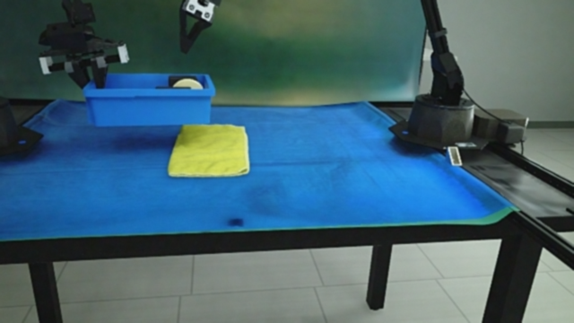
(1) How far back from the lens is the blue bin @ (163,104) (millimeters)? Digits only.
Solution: 836
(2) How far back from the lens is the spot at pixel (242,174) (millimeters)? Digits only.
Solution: 804
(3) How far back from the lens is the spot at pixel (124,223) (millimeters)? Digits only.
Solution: 621
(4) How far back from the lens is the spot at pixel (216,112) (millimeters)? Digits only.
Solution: 1214
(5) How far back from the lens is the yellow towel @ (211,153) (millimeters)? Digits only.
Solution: 867
